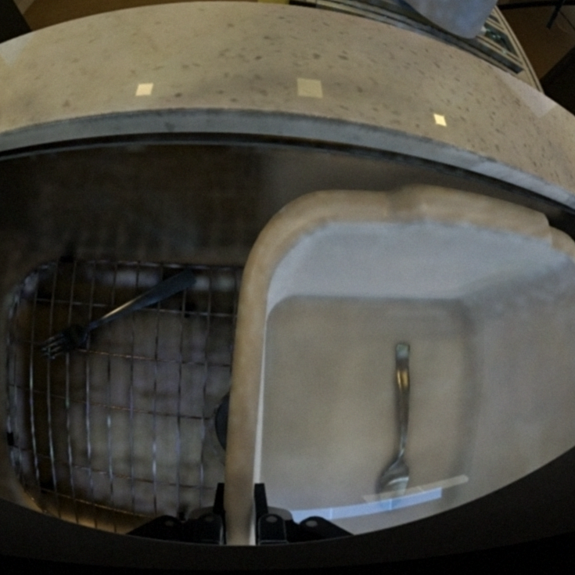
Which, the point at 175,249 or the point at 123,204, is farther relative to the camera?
the point at 175,249

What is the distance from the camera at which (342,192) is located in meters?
0.157

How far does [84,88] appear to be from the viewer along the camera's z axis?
106 millimetres

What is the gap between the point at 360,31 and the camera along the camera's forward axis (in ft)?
0.449

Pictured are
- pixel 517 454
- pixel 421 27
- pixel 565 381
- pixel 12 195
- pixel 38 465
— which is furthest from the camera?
pixel 421 27

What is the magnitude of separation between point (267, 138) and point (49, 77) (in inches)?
5.07

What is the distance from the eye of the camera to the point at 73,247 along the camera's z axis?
269mm

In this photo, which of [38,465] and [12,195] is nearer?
[12,195]

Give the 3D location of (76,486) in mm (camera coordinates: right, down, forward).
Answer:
(-258, 262, 273)

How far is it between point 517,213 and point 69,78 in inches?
10.96

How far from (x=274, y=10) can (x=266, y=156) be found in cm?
9.7

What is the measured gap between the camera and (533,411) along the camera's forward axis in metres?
0.235

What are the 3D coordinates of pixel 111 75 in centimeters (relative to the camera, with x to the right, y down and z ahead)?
(-8.3, -10.5, 10.9)

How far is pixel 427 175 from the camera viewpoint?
0.161 metres

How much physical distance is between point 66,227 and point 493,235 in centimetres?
33.0

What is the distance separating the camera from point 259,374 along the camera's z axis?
13.9cm

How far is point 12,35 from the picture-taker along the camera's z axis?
27.65 inches
